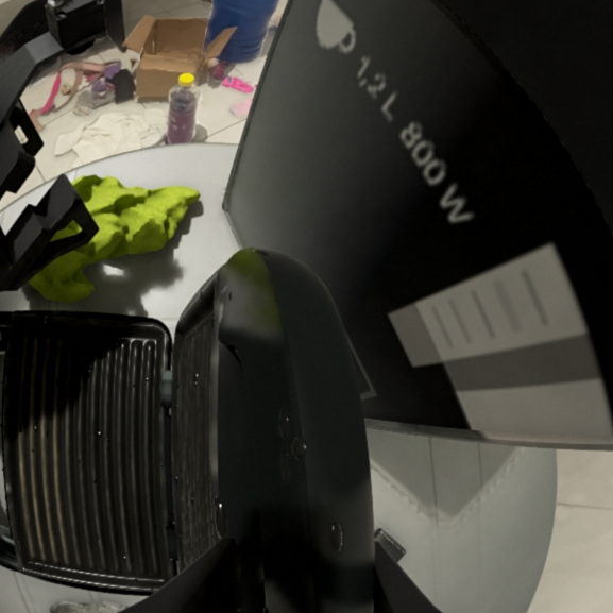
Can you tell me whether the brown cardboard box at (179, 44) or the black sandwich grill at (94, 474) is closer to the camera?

The black sandwich grill

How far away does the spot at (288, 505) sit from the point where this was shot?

2.4 inches

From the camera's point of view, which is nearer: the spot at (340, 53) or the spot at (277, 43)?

The spot at (340, 53)

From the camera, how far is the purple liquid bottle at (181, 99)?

34.9 inches

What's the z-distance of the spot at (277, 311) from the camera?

3.0 inches

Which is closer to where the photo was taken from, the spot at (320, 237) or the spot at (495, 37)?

The spot at (495, 37)

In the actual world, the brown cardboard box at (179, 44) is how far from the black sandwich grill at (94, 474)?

63.5 inches

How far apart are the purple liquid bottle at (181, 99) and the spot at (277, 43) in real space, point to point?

37.7 inches

